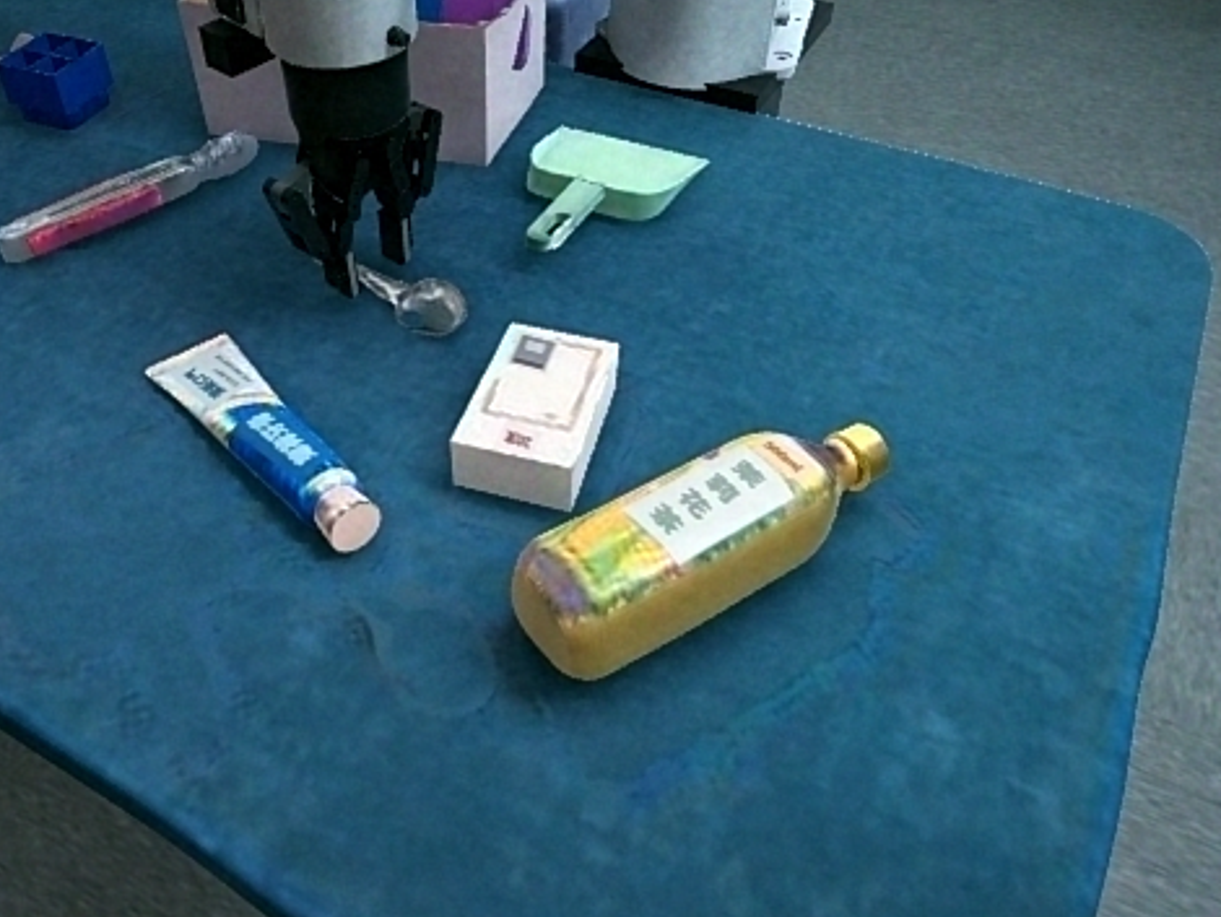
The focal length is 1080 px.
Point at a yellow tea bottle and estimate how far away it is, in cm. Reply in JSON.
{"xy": [694, 554], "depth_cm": 50.3}
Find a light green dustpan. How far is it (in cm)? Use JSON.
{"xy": [637, 180], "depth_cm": 84.3}
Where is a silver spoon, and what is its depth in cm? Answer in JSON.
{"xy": [450, 305], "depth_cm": 72.9}
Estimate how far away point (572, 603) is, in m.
0.49
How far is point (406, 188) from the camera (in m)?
0.71
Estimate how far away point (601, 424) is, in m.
0.65
